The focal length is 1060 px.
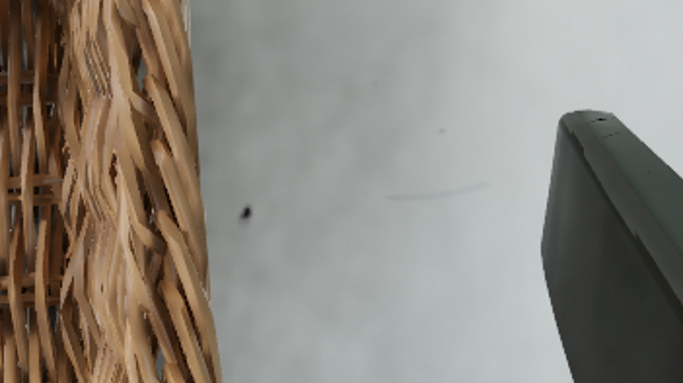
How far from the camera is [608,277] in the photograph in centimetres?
10.2

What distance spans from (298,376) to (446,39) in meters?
0.089

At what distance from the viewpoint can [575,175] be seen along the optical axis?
0.111 meters

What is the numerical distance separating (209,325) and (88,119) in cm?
6.0

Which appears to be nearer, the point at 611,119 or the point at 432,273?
the point at 611,119

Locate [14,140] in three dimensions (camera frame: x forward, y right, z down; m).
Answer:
(0.242, -0.075, -0.012)

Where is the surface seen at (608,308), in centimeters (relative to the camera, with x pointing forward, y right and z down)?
(10.3, 2.5, 1.1)

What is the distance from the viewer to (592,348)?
11.0 centimetres

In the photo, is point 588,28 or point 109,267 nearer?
point 109,267

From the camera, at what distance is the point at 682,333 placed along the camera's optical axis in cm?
8.2

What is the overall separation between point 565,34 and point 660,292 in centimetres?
18.1

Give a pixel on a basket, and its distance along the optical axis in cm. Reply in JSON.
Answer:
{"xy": [96, 0], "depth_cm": 19.8}

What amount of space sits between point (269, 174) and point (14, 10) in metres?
0.071

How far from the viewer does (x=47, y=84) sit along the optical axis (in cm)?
24.4

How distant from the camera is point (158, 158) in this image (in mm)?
188

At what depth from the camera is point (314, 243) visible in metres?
0.258

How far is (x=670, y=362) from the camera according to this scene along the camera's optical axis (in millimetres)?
85

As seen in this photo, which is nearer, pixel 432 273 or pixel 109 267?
pixel 109 267
